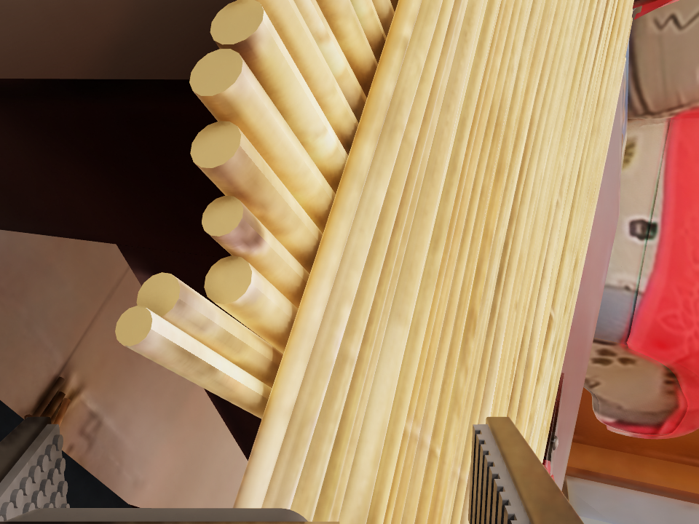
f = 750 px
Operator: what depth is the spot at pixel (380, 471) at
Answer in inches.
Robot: Around 7.4 in.
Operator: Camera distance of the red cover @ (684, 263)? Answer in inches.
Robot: Around 50.2 in.
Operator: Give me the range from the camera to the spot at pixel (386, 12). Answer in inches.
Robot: Estimated at 7.1 in.
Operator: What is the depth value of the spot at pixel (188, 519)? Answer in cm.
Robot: It's about 5.3 cm away.
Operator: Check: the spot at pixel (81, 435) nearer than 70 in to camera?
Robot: Yes
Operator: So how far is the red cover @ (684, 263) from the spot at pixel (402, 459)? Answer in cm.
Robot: Roughly 120.5 cm.
